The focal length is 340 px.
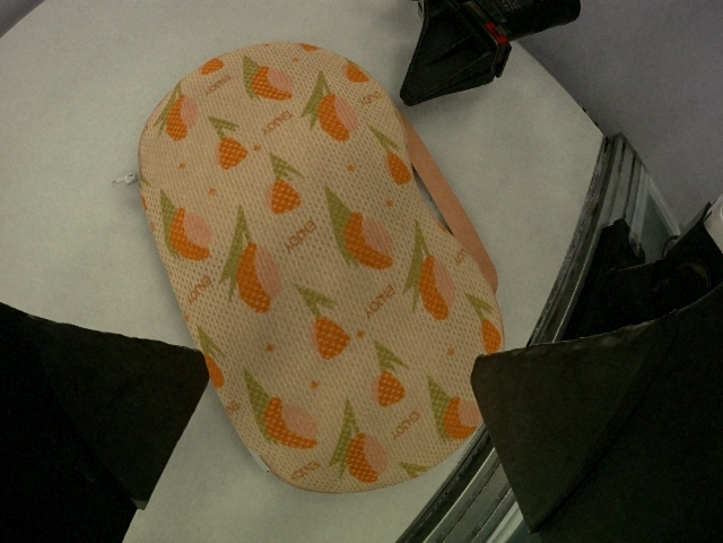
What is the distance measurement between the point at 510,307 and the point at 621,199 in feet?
0.913

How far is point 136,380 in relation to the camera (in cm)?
6.2

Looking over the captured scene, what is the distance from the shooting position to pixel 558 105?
0.352 metres

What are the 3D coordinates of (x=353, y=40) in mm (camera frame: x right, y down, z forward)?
(-8, -228, 278)

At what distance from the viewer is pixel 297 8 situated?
10.64 inches

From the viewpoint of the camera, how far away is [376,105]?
0.203 meters

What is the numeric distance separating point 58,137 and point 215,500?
31.4cm

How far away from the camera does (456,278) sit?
7.72 inches

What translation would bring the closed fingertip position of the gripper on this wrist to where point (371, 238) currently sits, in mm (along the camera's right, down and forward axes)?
(13, -40, 89)

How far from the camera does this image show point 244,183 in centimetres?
17.4

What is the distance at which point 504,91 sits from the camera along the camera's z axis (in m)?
0.323

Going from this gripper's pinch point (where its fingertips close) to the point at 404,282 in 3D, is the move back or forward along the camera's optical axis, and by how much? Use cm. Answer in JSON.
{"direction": "forward", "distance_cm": 9.1}

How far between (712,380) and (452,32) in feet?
0.962

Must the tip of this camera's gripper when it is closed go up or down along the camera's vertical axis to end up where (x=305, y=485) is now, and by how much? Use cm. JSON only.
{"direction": "down", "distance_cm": 10.5}

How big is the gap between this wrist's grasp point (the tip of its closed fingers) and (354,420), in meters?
0.099

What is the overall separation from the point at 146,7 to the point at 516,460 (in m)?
0.448

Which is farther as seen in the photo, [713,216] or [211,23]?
[211,23]

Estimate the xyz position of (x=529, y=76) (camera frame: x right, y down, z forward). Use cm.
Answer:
(21.7, -25.2, 34.7)

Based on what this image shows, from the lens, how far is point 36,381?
0.114 ft

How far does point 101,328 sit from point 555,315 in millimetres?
403

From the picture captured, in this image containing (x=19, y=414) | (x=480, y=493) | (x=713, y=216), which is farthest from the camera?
(x=480, y=493)

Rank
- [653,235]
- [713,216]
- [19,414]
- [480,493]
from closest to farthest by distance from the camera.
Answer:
[19,414]
[713,216]
[480,493]
[653,235]

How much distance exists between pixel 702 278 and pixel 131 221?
1.378 ft

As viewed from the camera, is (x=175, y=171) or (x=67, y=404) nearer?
(x=67, y=404)

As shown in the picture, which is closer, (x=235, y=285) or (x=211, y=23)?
(x=235, y=285)

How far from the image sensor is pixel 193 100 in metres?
0.180

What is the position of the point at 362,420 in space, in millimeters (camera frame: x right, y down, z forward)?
(0, 82, 173)
